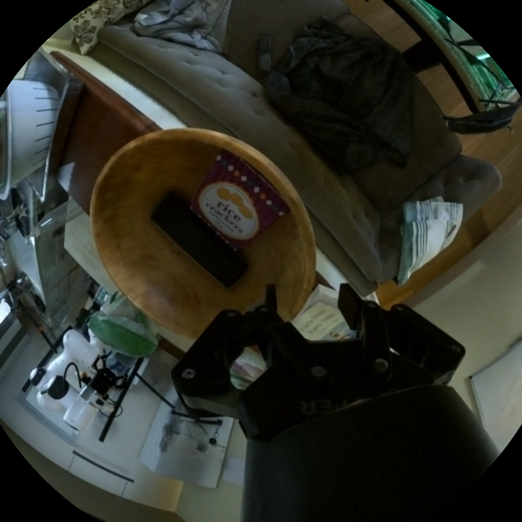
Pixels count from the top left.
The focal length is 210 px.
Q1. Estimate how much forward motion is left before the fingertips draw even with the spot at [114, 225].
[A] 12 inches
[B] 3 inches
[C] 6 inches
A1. [B]

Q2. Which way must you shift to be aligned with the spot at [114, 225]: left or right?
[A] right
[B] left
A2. [B]

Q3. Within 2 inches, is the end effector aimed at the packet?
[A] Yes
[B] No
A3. [B]

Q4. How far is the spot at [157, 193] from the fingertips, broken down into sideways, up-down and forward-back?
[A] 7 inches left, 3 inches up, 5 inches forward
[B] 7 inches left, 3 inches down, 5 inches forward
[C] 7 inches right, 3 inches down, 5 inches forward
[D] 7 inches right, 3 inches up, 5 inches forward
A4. [A]

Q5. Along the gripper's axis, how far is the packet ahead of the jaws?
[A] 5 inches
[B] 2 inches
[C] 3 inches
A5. [B]

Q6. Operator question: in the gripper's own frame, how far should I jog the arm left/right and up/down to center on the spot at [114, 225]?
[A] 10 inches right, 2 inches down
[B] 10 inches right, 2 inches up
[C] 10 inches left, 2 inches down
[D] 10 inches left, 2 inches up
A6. [D]

